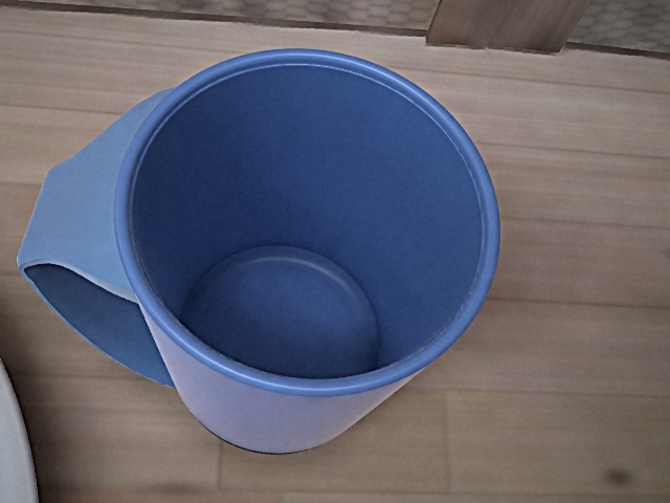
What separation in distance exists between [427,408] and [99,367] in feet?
0.35

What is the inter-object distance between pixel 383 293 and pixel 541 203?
0.289 feet

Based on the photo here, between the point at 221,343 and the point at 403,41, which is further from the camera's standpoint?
the point at 403,41

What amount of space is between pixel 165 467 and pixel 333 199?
9.5 centimetres

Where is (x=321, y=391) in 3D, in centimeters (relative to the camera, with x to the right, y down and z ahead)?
(-0.2, 2.6, 13.6)

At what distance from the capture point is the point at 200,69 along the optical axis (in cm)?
28.4

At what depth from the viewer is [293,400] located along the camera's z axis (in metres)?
0.14

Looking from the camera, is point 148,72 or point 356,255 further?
point 148,72

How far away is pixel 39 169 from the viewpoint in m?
0.26

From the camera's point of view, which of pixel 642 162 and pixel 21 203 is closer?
pixel 21 203

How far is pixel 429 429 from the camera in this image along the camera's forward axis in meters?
0.24

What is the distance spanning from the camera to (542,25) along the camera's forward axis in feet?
0.97

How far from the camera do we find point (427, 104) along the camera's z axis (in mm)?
167

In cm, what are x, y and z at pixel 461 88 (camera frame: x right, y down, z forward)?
(5.1, -6.6, 29.9)

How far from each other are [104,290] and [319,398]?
0.301 feet

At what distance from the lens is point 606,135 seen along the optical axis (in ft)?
0.98

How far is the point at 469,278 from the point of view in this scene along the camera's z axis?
0.16m

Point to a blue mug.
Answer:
[184,247]
